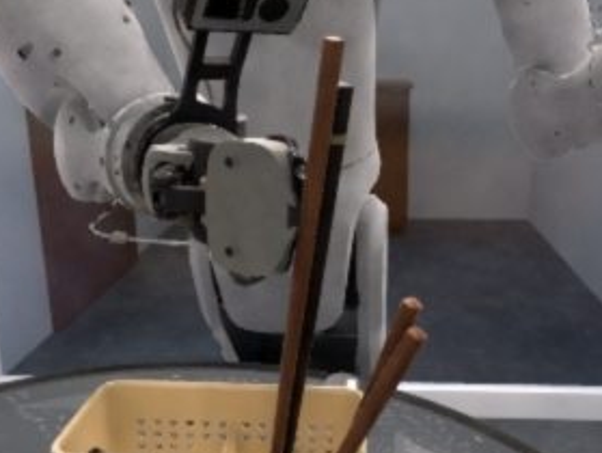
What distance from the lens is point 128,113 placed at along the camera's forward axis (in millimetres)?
419

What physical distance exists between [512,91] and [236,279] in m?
0.43

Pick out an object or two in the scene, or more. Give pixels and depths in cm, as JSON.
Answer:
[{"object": "brown wooden chopstick", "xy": [309, 203], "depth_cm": 27.5}]

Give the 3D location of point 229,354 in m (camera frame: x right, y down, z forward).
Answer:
(-0.101, 0.184, 0.972)

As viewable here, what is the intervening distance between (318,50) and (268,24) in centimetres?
33.5

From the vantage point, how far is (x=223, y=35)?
688mm

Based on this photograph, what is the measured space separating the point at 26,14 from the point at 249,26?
0.527ft

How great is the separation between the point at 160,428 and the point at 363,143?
0.46m

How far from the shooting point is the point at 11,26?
430 millimetres

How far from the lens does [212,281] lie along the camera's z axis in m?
0.85

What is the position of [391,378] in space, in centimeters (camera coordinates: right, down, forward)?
(3.7, 6.1, 27.0)

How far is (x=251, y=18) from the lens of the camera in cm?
35.3

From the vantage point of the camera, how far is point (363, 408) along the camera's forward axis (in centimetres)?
28.6

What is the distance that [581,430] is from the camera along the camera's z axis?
1.87 m

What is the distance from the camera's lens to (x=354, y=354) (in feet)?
3.65
